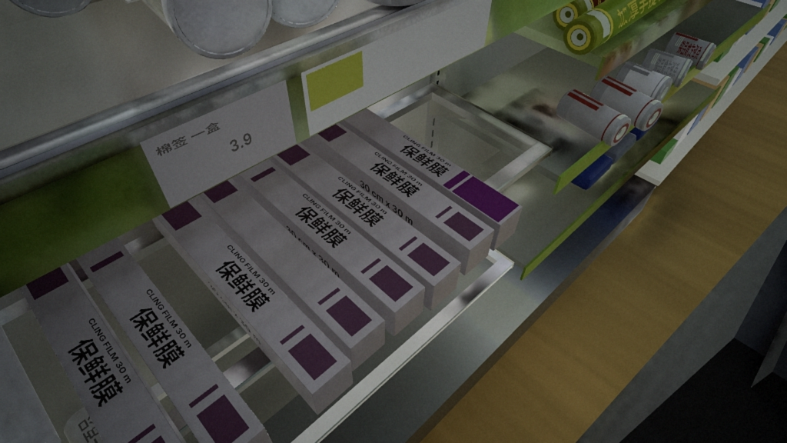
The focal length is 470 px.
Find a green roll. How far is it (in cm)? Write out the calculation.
Pixel: (599, 28)
Edges: (602, 2), (620, 31)
Size in pixels = √((620 - 602)² + (31 - 2)²) = 34 px
Real size ≈ 4.2 cm
Depth = focal length × real size / size in pixels = 470 × 4.2 / 34 = 58.1 cm
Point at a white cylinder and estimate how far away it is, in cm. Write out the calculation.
Pixel: (614, 125)
Edges: (560, 100), (625, 135)
Size in pixels = √((625 - 560)² + (135 - 100)²) = 74 px
Real size ≈ 11.8 cm
Depth = focal length × real size / size in pixels = 470 × 11.8 / 74 = 74.9 cm
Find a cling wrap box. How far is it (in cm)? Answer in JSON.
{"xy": [157, 339], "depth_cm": 40.4}
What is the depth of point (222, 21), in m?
0.262
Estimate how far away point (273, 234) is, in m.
0.487
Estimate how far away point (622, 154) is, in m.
1.083
